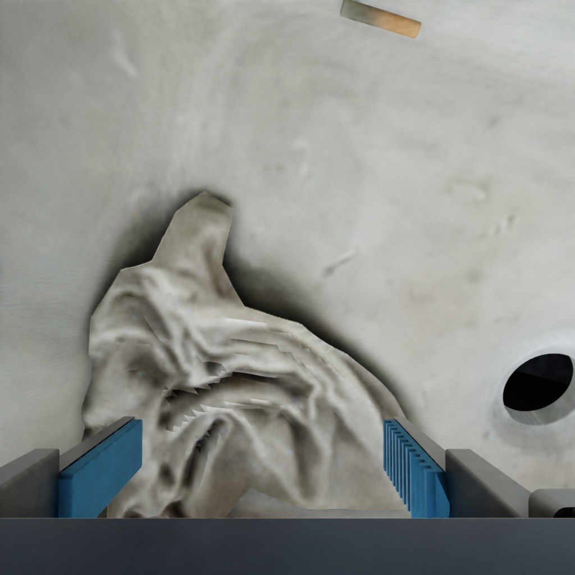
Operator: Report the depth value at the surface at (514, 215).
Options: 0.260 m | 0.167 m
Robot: 0.167 m
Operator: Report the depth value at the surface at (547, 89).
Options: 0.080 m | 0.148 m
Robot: 0.148 m
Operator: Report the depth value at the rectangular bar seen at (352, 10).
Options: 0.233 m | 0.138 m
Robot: 0.138 m
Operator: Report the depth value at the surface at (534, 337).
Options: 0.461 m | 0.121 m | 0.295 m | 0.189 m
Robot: 0.189 m
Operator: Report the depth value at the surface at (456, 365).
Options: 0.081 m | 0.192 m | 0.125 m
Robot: 0.192 m
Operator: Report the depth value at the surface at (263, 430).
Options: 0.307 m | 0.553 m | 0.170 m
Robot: 0.170 m
